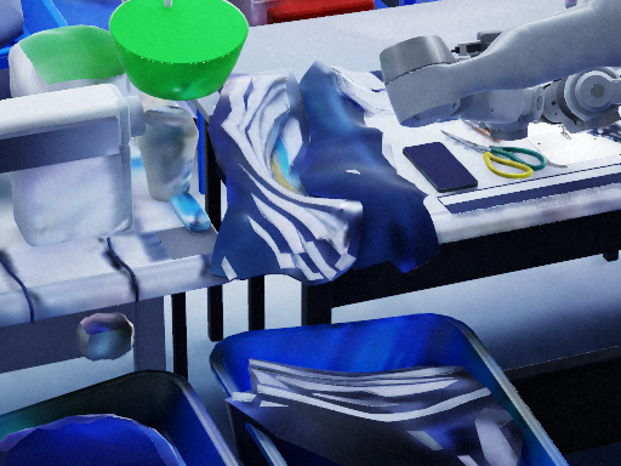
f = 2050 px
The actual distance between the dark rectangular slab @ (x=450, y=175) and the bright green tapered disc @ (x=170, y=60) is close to 0.51m.
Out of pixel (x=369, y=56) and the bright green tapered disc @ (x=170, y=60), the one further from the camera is pixel (x=369, y=56).
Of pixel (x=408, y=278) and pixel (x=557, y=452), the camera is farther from pixel (x=408, y=278).
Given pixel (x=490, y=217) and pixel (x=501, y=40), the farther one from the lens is pixel (x=490, y=217).
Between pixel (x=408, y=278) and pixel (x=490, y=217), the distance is 0.39m.
